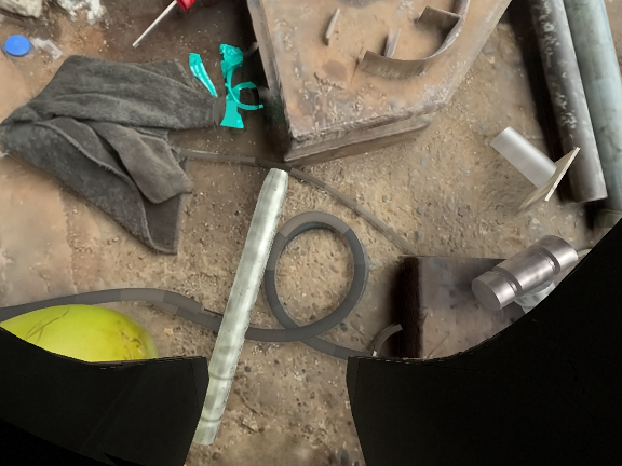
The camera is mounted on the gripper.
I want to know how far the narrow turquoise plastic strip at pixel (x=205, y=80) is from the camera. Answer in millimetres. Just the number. 408
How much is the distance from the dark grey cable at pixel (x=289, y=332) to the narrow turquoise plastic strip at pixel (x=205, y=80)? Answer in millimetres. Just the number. 343
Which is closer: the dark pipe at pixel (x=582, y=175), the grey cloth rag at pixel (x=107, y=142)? grey cloth rag
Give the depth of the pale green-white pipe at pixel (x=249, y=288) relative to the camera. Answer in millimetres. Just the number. 373
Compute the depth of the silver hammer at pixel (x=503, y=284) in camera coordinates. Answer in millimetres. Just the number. 325
